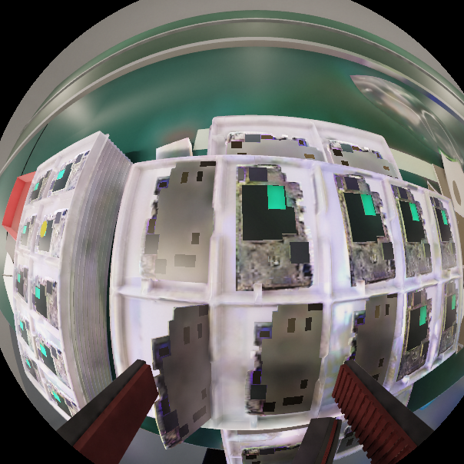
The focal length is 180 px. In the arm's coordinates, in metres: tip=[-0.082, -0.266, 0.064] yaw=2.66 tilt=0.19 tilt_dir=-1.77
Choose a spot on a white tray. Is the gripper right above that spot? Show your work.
White tray: at (311, 129)
Going straight down, the gripper lands at: (247, 350)
Error right in the image ≈ 0.070 m
Error up in the image ≈ 0.203 m
Image right, in the arm's axes = (cos(yaw), sin(yaw)) = (cos(2.66), sin(2.66)) = (-0.886, 0.463)
Image up, in the arm's axes = (-sin(yaw), cos(yaw)) = (-0.463, -0.886)
Move = error right × image right + error up × image up = 0.070 × (-0.886, 0.463) + 0.203 × (-0.463, -0.886) = (-0.156, -0.147) m
New position = tip + move = (-0.082, -0.266) + (-0.156, -0.147) = (-0.238, -0.413) m
Distance to move = √((-0.156)² + (-0.147)²) = 0.214 m
Lined up (within 0.02 m)? 0.214 ≥ 0.02, so no
